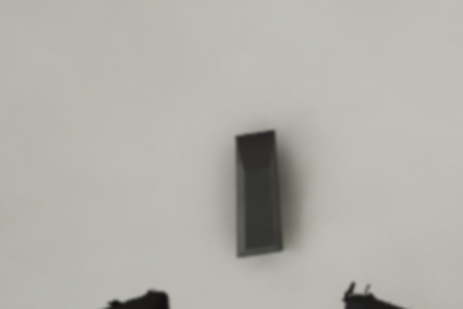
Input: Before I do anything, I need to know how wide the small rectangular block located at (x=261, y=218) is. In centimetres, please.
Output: About 1.3 centimetres.
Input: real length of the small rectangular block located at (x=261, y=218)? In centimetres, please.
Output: About 4.0 centimetres.
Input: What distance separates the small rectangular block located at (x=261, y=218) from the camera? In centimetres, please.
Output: About 23.6 centimetres.
